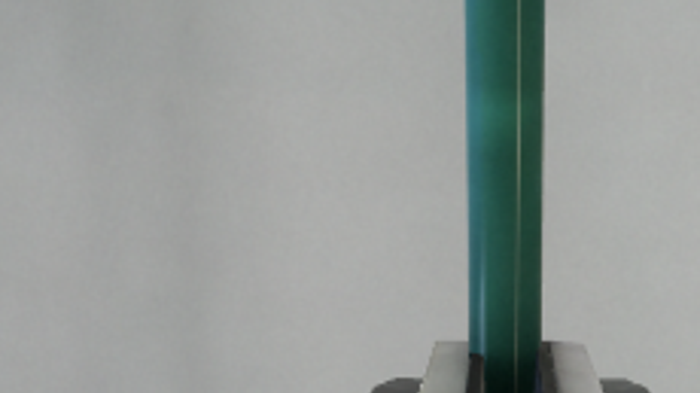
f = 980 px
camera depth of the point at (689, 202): 197 millimetres
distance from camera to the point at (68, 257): 224 millimetres
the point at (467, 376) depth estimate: 106 millimetres
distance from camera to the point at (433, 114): 199 millimetres
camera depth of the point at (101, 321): 229 millimetres
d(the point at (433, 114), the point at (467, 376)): 100 millimetres
